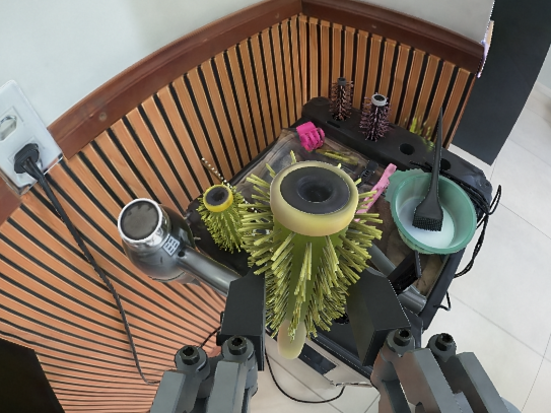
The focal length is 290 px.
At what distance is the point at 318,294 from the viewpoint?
11.2 cm

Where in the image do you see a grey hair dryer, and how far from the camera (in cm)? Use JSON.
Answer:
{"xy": [138, 225], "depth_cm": 28.4}

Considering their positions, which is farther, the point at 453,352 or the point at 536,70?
the point at 536,70

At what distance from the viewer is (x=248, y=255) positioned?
0.373 metres

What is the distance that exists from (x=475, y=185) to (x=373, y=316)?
43.2 centimetres

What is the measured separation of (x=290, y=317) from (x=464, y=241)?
29.3 cm

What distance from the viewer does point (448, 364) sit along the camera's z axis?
2.44 inches

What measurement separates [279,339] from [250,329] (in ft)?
0.448

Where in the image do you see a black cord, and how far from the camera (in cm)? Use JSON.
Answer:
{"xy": [55, 202], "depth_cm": 27.1}

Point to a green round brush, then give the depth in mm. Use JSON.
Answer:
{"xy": [299, 192], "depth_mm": 97}

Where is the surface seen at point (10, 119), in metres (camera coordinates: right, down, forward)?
(-0.279, -0.089, 0.208)

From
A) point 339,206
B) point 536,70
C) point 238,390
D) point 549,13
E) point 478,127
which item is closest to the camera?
point 238,390

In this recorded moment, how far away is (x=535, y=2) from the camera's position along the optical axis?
0.698 meters

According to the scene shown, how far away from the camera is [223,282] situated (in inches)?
12.15

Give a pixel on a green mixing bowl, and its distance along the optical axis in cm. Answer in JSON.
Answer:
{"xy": [456, 219], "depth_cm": 37.3}

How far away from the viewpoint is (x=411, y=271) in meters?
0.229

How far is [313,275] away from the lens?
111 mm

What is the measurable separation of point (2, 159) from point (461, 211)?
0.587 m

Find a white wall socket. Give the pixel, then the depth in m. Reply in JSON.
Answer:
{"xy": [2, 136], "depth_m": 0.208}

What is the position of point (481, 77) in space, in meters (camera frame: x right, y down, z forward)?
(1.104, -0.680, 1.186)

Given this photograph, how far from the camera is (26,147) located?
231 millimetres

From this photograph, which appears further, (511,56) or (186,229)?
(511,56)
